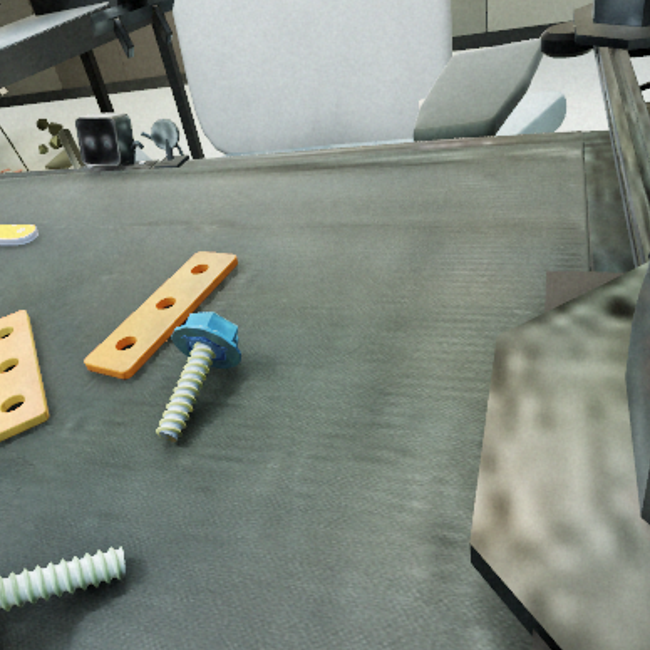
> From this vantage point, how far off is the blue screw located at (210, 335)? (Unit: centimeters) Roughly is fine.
27
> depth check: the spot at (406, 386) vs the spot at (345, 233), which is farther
spot at (345, 233)
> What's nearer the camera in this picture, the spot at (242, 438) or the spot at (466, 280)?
spot at (242, 438)
